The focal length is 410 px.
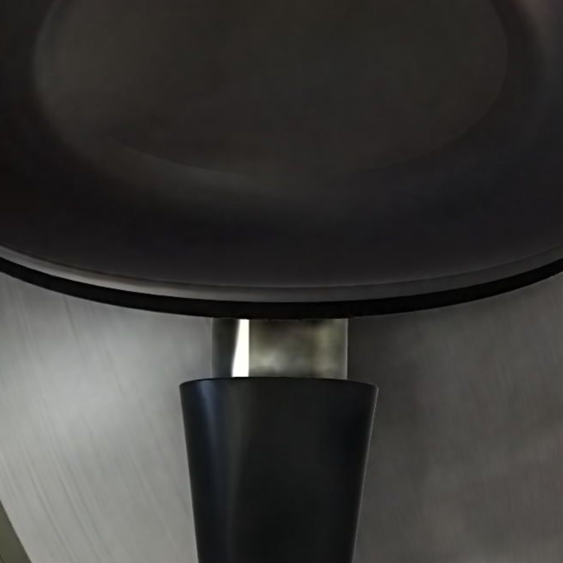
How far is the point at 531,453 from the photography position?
0.126 meters

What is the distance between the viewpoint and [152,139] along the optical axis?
137 mm

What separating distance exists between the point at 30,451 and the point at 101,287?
9.7 centimetres

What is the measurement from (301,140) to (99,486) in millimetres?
141

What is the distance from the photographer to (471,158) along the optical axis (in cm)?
14.0

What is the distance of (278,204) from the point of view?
13.5cm

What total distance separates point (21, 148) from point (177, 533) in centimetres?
15.6

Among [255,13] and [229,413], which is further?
[255,13]

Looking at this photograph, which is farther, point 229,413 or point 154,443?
point 154,443

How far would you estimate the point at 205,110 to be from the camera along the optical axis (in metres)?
0.139

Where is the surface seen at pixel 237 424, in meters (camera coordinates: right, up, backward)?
(-0.008, -0.027, -0.073)

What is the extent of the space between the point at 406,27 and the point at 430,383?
14.9 centimetres

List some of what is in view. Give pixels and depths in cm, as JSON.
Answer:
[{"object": "black frying pan", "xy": [339, 162], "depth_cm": 13.7}]

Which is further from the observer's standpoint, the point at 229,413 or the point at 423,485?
the point at 423,485

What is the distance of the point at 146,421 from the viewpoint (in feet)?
0.411

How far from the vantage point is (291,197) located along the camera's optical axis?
0.444 feet

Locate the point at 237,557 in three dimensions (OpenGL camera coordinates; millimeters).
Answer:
(-8, -48, -59)

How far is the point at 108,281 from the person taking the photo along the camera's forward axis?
74mm
